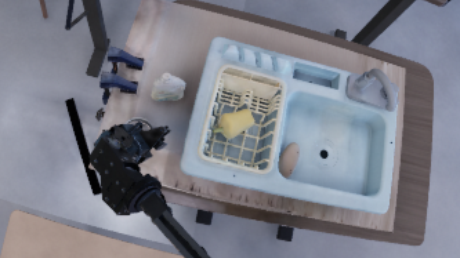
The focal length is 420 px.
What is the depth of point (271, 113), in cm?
78.6
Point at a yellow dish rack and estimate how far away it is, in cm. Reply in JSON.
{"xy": [230, 73], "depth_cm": 77.4}
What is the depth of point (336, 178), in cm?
79.7
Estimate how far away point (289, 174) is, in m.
0.75
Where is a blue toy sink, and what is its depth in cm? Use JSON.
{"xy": [354, 170], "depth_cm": 80.9}
